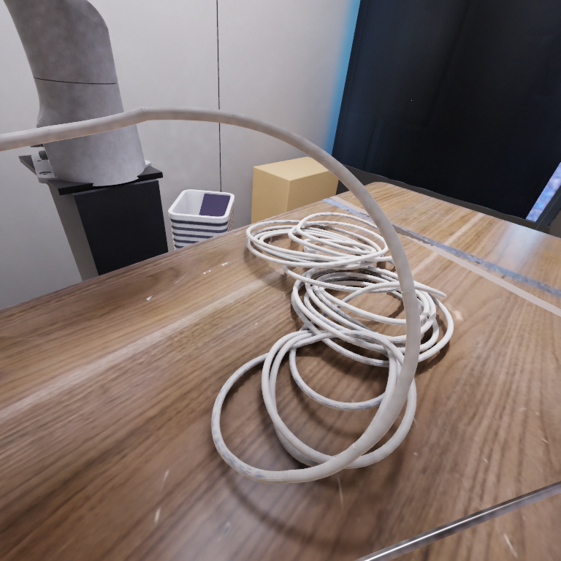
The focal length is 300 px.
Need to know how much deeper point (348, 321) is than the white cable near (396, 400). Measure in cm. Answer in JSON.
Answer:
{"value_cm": 13.1}
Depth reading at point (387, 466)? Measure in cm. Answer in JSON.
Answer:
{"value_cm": 18.1}
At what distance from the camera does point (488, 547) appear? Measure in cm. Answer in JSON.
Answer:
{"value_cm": 15.4}
